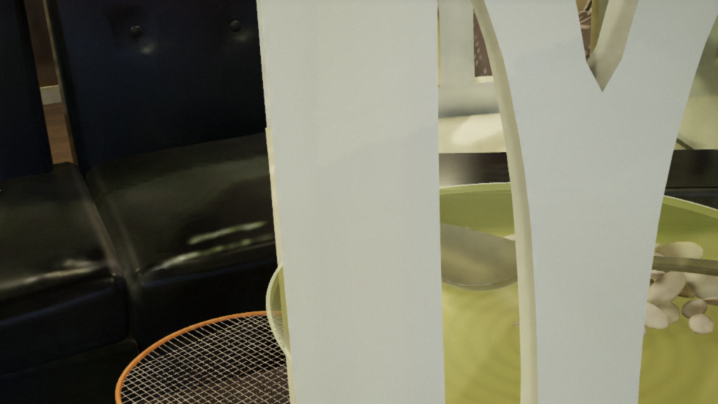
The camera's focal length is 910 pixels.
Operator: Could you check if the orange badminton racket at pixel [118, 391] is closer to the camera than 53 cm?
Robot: nope
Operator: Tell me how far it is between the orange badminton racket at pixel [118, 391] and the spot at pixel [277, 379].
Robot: roughly 17.5 cm
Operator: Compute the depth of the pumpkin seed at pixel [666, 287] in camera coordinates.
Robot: roughly 32.6 cm
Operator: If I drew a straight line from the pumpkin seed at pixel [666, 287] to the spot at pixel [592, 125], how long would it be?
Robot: roughly 18.6 cm
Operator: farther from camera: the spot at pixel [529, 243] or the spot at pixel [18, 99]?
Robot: the spot at pixel [18, 99]
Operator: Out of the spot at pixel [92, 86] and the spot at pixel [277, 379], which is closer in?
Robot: the spot at pixel [277, 379]
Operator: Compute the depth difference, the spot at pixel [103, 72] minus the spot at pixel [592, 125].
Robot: roughly 158.9 cm
